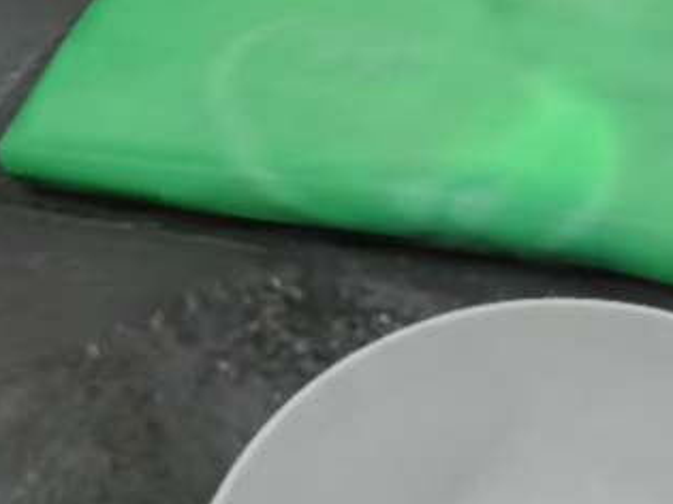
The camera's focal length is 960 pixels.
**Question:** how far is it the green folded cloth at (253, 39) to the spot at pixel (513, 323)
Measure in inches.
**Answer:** 8.8 inches

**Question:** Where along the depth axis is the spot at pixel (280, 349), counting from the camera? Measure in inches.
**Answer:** 13.5 inches

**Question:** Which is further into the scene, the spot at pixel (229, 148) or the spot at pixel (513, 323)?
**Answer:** The spot at pixel (229, 148)

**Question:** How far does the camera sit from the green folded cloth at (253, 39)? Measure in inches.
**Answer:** 17.1 inches

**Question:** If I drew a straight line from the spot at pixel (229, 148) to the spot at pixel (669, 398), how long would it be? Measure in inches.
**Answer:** 8.0 inches

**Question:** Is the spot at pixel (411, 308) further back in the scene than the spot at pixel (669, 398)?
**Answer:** Yep

